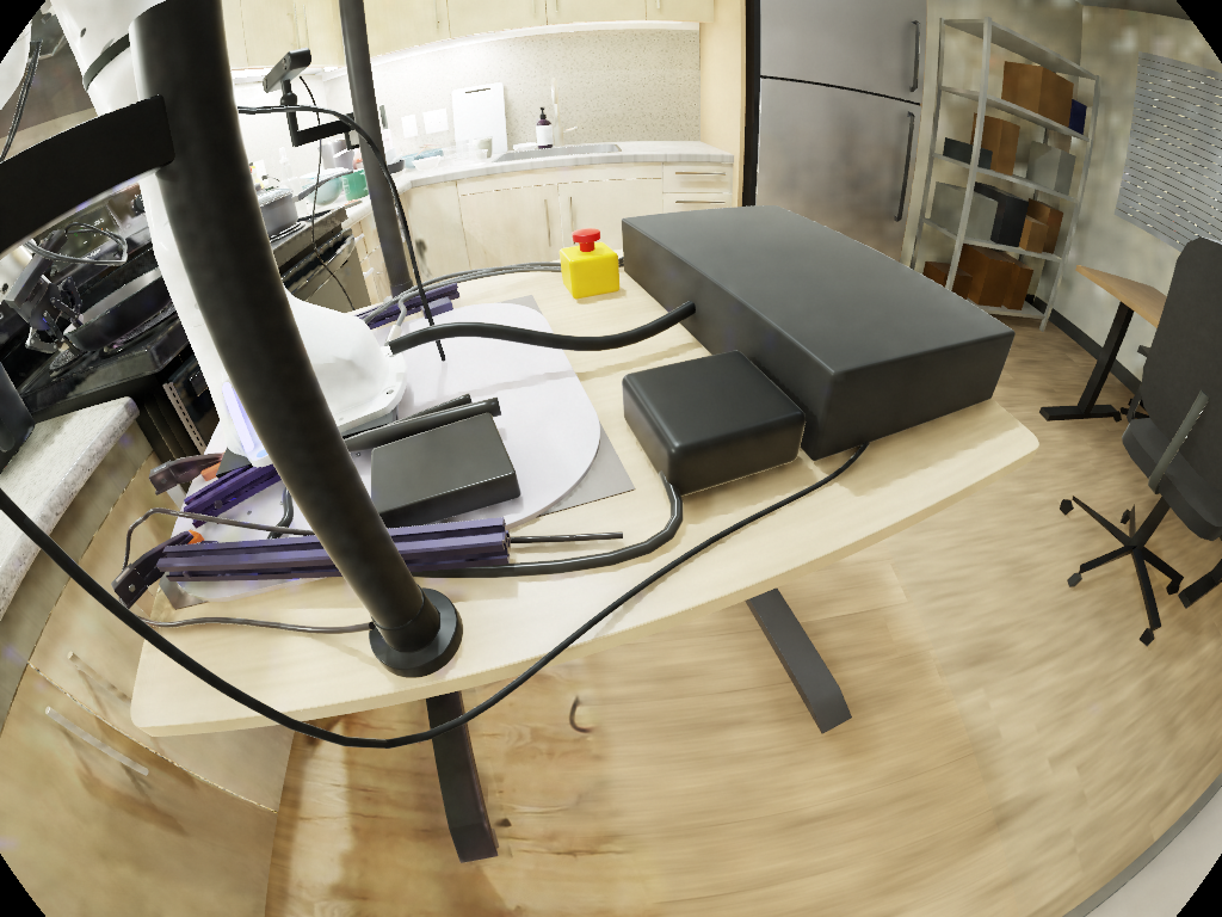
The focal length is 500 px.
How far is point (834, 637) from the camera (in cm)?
110.6
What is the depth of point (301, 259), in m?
0.893
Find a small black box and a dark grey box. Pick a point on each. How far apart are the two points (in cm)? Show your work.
Small black box: pixel (736, 405), depth ≈ 38.2 cm
Dark grey box: pixel (936, 357), depth ≈ 37.3 cm
Gap across the image ≈ 19.5 cm
Depth gap = 38.2 - 37.3 = 0.9 cm
Straight-line distance = √(gap across the image² + depth gap²) = √(19.5² + 0.9²) = 19.5 cm
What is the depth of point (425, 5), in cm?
138.0
